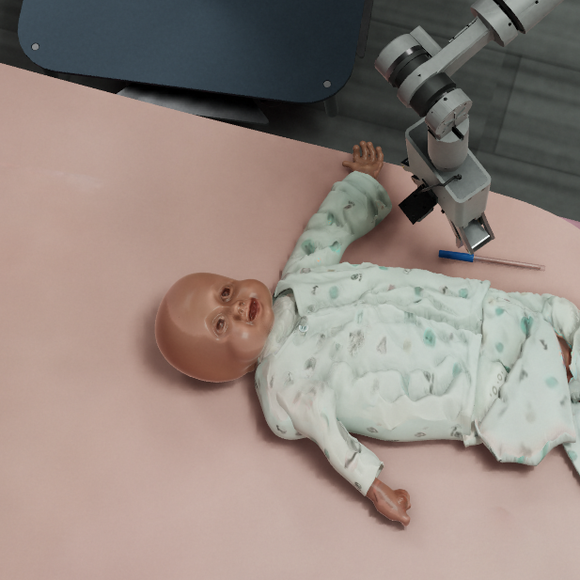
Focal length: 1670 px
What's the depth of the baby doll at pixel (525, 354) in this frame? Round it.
1.9 meters.
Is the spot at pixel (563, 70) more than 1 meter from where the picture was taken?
Yes.
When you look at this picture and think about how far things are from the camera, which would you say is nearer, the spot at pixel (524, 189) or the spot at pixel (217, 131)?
The spot at pixel (217, 131).
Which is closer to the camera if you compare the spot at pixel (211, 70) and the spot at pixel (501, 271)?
The spot at pixel (501, 271).
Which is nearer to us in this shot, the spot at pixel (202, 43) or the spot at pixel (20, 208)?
The spot at pixel (20, 208).
